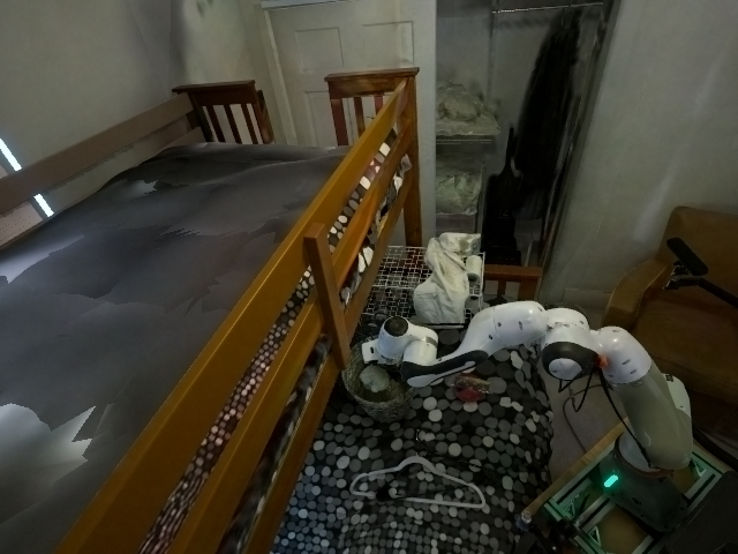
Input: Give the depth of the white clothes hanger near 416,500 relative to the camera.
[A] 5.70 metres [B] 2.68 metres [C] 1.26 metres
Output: [C] 1.26 metres
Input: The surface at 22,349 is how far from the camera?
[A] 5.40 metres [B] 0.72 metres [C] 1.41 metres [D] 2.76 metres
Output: [B] 0.72 metres
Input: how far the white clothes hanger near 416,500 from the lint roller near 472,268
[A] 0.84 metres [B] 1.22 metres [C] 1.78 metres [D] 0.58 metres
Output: [A] 0.84 metres
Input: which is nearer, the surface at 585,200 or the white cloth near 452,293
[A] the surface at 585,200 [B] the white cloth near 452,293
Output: [B] the white cloth near 452,293
